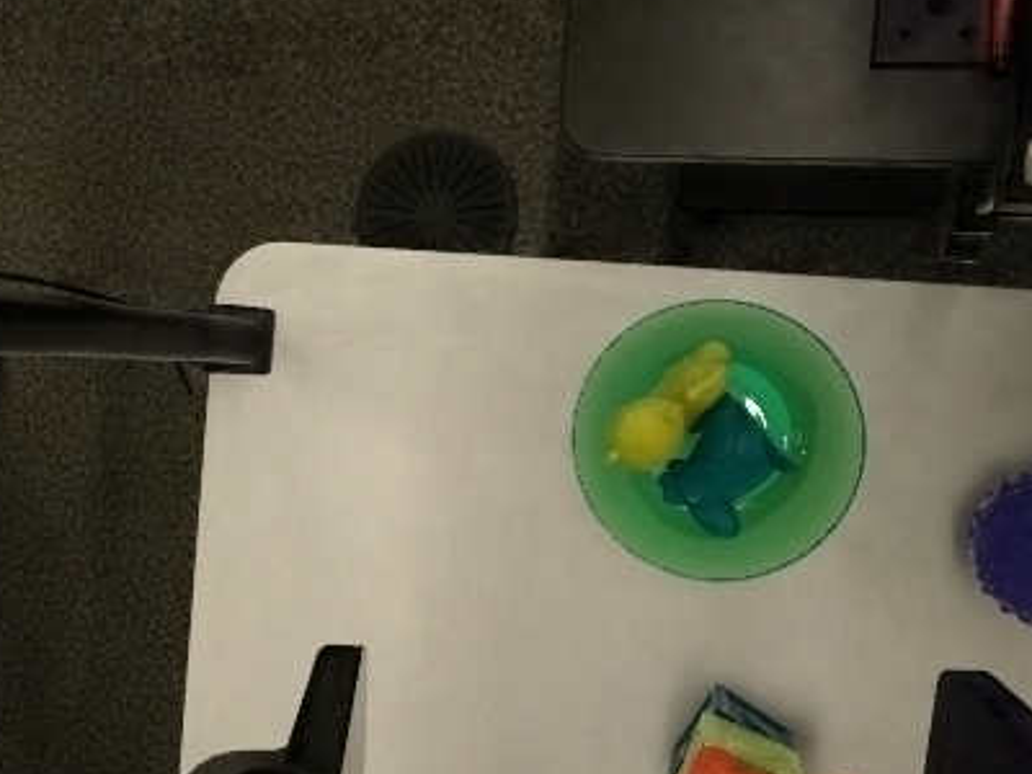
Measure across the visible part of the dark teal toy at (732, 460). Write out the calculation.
Real size ~ 6.5 cm
Edge pixels: (686, 509), (766, 426)
Size in pixels = sqrt((766 - 686)**2 + (509 - 426)**2) = 115 px
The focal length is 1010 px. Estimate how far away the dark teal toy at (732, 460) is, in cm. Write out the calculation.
Depth = focal length * real size / size in pixels = 1010 * 6.5 / 115 = 57.1 cm
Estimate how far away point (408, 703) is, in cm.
67.7
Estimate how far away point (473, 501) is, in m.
0.661
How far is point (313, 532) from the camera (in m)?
0.691
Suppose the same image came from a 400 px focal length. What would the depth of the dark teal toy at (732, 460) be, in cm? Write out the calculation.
Depth = focal length * real size / size in pixels = 400 * 6.5 / 115 = 22.6 cm
